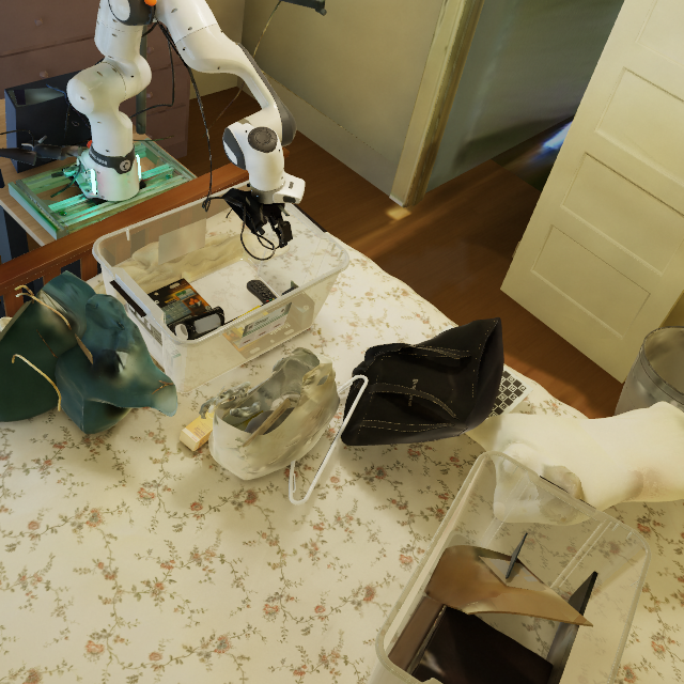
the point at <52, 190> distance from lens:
2.34 metres
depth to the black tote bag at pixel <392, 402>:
1.95 metres
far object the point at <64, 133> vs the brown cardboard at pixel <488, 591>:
the point at <64, 133>
